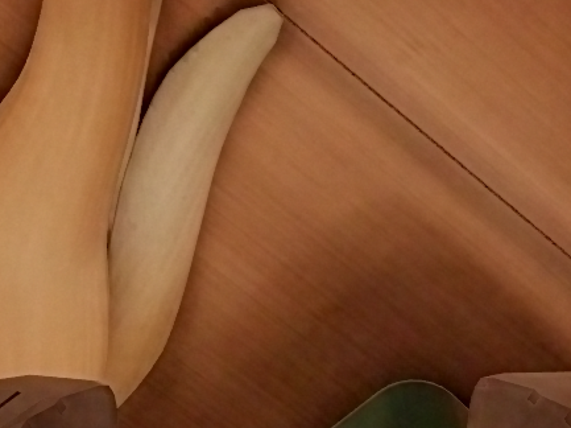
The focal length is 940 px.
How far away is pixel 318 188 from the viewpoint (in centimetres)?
20.5

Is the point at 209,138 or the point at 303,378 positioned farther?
the point at 303,378

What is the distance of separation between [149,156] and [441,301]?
0.074m

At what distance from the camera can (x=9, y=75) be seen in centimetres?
19.6

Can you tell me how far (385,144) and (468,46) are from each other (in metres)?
0.026

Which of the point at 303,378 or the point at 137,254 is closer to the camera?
the point at 137,254

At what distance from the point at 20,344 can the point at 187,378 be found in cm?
5.4

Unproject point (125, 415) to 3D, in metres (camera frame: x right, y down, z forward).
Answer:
(-0.039, 0.050, 0.230)

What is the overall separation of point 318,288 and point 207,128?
0.047m

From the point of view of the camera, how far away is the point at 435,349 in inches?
8.67

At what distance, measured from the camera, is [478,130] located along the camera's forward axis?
0.199 metres

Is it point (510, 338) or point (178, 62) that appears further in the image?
point (510, 338)

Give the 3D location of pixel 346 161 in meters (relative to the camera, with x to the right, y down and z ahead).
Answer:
(0.013, -0.011, 0.202)

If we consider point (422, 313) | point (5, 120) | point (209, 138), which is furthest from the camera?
point (422, 313)

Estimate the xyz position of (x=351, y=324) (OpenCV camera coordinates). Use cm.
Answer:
(1.5, 2.5, 21.8)

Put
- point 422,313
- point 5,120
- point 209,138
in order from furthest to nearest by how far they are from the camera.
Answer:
point 422,313 → point 209,138 → point 5,120

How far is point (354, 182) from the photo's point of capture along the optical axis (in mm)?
204

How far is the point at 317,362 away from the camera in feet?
0.730

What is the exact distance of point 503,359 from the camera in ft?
0.725

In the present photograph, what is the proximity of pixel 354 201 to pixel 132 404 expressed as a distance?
76 millimetres

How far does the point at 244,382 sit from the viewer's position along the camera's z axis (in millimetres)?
225

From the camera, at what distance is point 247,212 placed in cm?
20.7

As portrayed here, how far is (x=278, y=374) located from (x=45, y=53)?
3.83 inches
